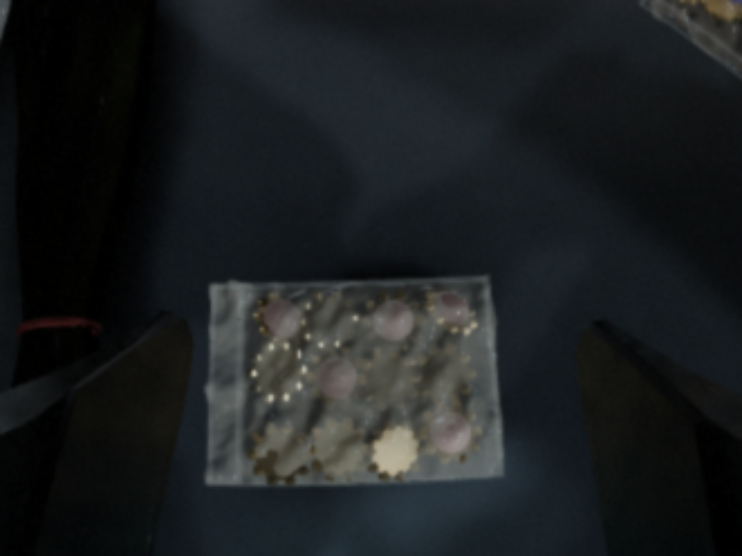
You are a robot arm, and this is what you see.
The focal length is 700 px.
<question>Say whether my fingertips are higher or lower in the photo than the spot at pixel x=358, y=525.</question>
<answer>higher</answer>
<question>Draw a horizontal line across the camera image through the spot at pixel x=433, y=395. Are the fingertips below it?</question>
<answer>no</answer>
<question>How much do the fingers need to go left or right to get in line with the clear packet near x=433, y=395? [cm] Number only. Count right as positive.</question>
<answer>+1.4</answer>
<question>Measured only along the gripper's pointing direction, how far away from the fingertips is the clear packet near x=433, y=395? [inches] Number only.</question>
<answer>0.2</answer>
